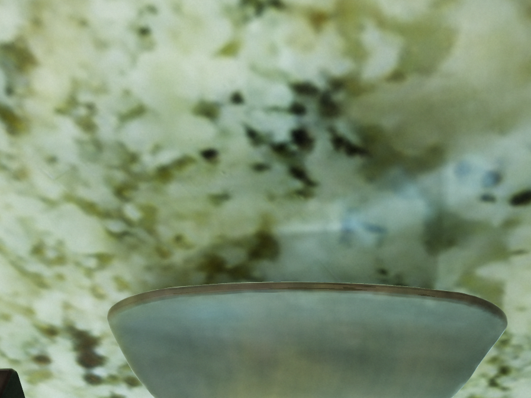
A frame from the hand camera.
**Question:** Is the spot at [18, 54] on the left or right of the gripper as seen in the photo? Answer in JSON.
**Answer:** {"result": "left"}

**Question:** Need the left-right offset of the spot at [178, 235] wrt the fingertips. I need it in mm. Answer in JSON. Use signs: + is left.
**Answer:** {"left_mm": 25}

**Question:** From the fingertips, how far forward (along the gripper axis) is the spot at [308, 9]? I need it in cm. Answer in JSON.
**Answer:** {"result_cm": 2.3}

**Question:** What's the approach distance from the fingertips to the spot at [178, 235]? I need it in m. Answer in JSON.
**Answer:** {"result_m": 0.028}

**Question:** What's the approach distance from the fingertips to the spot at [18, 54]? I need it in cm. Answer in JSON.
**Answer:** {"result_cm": 2.4}

